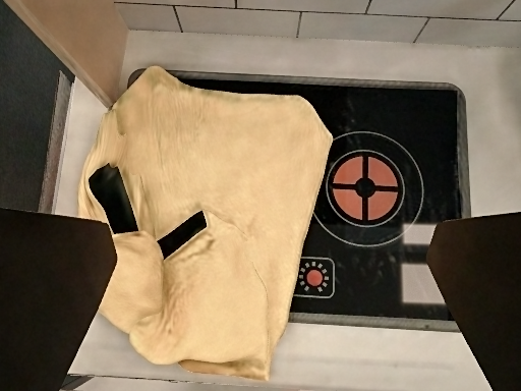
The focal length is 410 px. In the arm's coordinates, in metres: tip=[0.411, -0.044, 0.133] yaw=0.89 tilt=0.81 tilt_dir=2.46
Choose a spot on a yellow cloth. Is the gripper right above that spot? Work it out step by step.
Yellow cloth: pixel (201, 255)
Spot straight below the gripper: (266, 262)
Error right in the picture ≈ -0.046 m
Error up in the picture ≈ 0.005 m
Picture right, in the arm's axes = (cos(yaw), sin(yaw)) = (cos(0.89), sin(0.89)) = (0.629, 0.777)
Picture up, in the arm's axes = (-sin(yaw), cos(yaw)) = (-0.777, 0.629)
Move = error right × picture right + error up × picture up = -0.046 × (0.629, 0.777) + 0.005 × (-0.777, 0.629) = (-0.033, -0.033) m
Target = tip + move = (0.411, -0.044) + (-0.033, -0.033) = (0.378, -0.077) m
Length of the move = √((-0.033)² + (-0.033)²) = 0.047 m
Lined up (within 0.02 m)? 0.047 ≥ 0.02, so no
